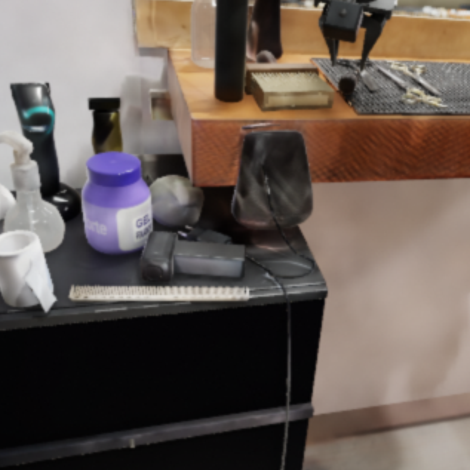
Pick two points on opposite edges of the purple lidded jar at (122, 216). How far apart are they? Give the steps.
Actual span ≈ 8.7 cm
Opposite edges: (83, 216), (152, 216)
Apparent span = 152 - 83 = 69 px
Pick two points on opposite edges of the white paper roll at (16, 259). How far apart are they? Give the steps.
Actual span ≈ 8.7 cm
Opposite edges: (8, 231), (30, 305)
Apparent span = √((30 - 8)² + (305 - 231)²) = 77 px
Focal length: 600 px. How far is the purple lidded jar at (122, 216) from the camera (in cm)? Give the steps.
Distance = focal length · actual span / apparent span = 600 · 8.7 / 69 = 75.7 cm
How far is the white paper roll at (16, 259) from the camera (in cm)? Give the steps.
Distance = focal length · actual span / apparent span = 600 · 8.7 / 77 = 67.8 cm
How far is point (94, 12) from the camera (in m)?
0.932
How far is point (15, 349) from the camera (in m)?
0.719
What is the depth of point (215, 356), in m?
0.818
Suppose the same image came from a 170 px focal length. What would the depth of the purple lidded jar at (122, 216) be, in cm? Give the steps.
Distance = focal length · actual span / apparent span = 170 · 8.7 / 69 = 21.4 cm
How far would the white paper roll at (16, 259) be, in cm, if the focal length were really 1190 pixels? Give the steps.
Distance = focal length · actual span / apparent span = 1190 · 8.7 / 77 = 134.5 cm
